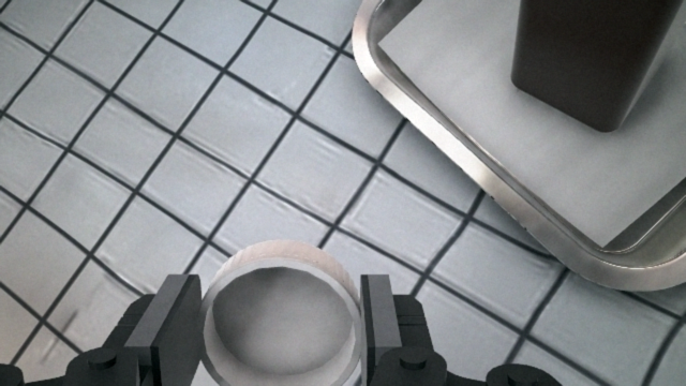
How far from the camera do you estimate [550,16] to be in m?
0.240

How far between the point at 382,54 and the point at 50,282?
0.638ft

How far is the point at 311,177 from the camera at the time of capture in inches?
12.49

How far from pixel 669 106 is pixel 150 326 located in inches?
9.53

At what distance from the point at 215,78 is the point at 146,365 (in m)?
0.235

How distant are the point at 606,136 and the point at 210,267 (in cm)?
18.6

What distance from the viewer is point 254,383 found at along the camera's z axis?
0.565 ft

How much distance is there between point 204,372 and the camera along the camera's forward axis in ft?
0.985

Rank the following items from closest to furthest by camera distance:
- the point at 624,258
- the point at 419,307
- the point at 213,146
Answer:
the point at 419,307
the point at 624,258
the point at 213,146

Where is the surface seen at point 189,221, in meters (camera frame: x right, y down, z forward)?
(-0.074, 0.014, 0.324)

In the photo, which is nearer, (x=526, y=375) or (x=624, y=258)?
(x=526, y=375)

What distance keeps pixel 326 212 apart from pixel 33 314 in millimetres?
151

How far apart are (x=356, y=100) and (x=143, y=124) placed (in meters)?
0.111

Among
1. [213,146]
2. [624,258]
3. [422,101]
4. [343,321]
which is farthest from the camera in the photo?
[213,146]

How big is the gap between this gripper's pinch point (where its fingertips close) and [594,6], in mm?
146

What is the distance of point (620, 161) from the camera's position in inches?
11.22

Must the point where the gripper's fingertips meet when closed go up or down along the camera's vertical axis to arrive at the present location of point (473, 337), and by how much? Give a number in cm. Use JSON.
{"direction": "down", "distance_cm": 3.0}

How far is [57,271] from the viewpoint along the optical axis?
1.082 ft

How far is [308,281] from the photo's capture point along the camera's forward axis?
17.1 centimetres

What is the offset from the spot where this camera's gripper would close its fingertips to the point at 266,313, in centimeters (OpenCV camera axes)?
(-0.5, 0.1, 1.3)

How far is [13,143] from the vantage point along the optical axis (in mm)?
358

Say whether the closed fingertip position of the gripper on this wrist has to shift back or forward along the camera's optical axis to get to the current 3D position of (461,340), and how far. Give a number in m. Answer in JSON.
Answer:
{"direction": "forward", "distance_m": 0.121}

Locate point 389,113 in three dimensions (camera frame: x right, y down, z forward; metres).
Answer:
(0.022, -0.038, 0.318)

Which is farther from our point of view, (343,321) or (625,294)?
(625,294)

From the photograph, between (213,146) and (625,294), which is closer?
(625,294)

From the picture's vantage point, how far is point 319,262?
0.528 feet

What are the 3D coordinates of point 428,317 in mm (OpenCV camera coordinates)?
(36, 53, 287)
